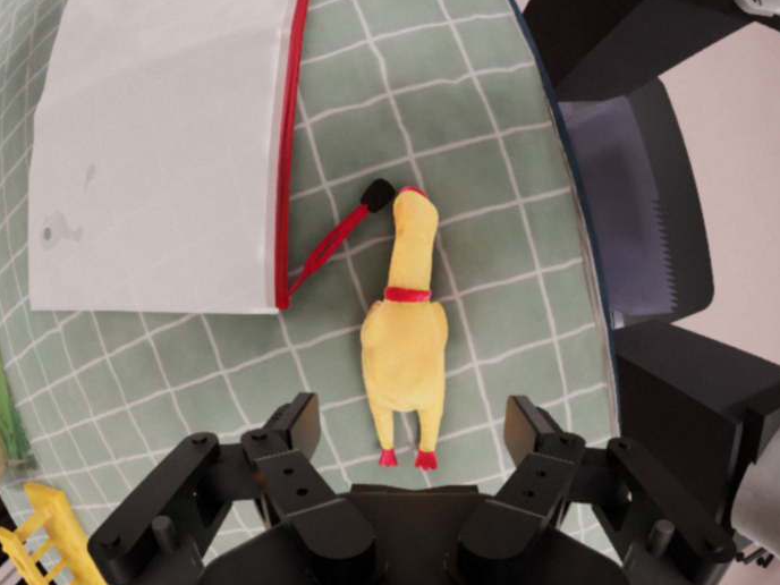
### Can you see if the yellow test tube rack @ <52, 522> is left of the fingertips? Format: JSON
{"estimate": true}

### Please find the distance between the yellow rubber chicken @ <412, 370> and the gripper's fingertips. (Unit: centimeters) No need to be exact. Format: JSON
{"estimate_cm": 3}

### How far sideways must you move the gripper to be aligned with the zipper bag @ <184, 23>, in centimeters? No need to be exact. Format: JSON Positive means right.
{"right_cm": -15}

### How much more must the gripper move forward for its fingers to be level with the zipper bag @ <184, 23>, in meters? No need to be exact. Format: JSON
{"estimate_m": 0.05}

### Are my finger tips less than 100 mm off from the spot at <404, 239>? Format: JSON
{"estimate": true}

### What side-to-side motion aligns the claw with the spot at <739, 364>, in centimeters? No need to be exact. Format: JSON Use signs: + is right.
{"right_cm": 37}

